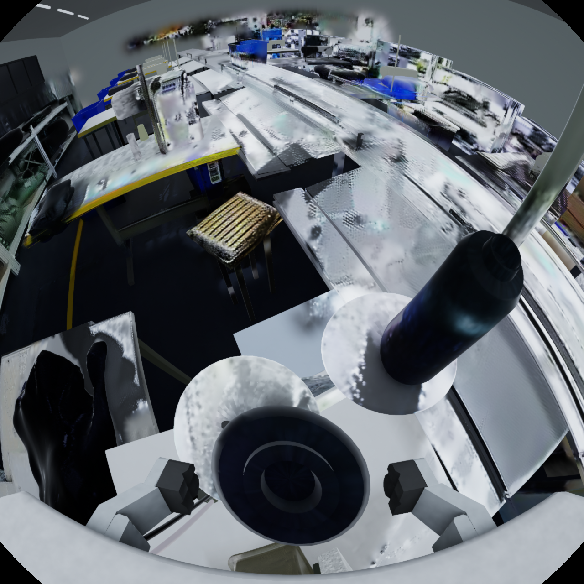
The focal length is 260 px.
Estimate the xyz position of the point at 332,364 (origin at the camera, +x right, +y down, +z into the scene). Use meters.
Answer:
(0.034, 0.061, 0.215)

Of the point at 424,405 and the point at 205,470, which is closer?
the point at 205,470

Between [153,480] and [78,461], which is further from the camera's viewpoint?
[78,461]

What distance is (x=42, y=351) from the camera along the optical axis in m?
0.59

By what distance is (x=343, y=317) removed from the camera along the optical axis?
238mm

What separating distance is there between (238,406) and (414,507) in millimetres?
155

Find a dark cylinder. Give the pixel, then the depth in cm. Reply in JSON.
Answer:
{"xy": [315, 467], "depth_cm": 5.6}

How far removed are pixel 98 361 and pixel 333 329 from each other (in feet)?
2.50

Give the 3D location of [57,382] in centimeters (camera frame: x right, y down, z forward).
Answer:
(-73.2, 28.2, 56.1)

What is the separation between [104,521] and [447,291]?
0.568ft

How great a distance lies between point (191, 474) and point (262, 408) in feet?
0.15

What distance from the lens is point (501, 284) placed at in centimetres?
9.8

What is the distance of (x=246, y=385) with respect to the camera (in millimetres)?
205

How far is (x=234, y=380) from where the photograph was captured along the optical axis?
0.21m

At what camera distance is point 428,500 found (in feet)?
0.21

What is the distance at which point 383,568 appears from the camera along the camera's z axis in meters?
0.04

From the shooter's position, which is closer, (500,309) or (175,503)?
(175,503)

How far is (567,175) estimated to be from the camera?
0.309 feet
